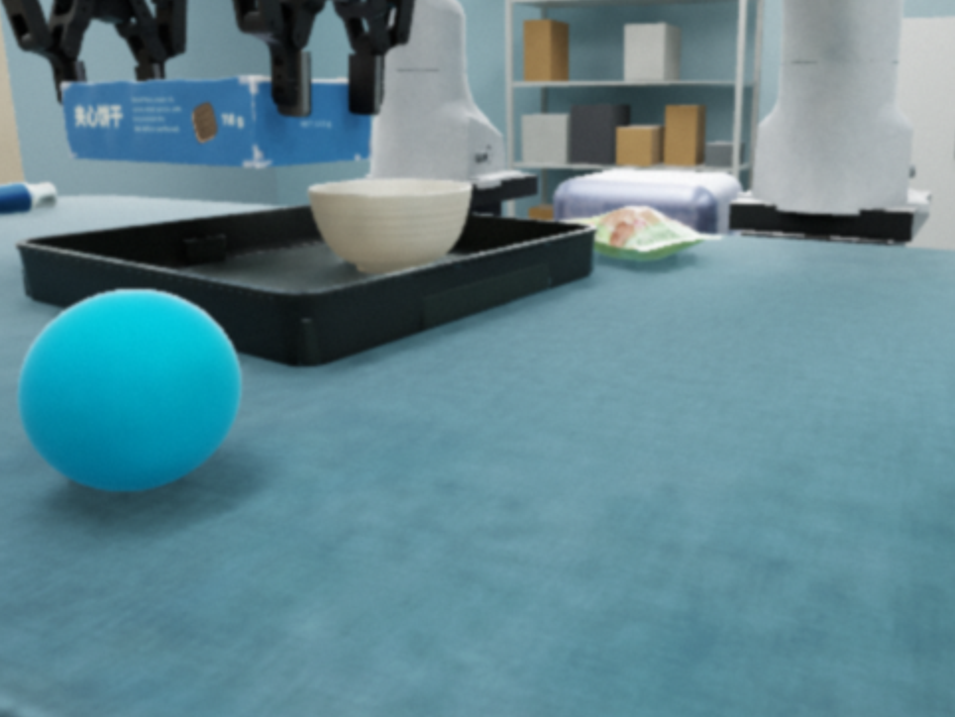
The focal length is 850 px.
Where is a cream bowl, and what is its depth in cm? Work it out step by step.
Location: (353, 228)
Edge pixels: (317, 226), (463, 226)
Apparent size = 463 - 317 = 146 px
Actual size: about 10.2 cm
Distance from the camera = focal length * actual size / apparent size = 850 * 10.2 / 146 = 59.4 cm
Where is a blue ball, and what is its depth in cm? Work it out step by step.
Location: (165, 395)
Edge pixels: (129, 289), (129, 491)
Apparent size = 491 - 289 = 202 px
Actual size: about 6.2 cm
Distance from the camera = focal length * actual size / apparent size = 850 * 6.2 / 202 = 26.1 cm
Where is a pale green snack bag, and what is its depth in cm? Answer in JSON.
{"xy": [631, 236], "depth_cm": 65.1}
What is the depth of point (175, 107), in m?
0.530
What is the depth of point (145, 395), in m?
0.250
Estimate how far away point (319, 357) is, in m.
0.404
